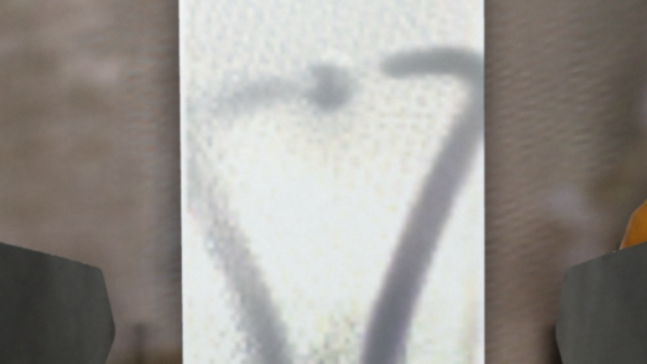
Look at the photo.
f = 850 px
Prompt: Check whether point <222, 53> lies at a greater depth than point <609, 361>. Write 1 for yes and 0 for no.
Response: 1

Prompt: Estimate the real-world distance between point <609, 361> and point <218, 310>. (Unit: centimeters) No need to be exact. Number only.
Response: 6

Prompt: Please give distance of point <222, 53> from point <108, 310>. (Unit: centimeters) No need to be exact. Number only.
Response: 4

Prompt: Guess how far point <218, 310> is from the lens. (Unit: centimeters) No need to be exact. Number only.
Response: 13

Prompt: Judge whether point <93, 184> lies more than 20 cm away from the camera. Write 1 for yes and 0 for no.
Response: 0

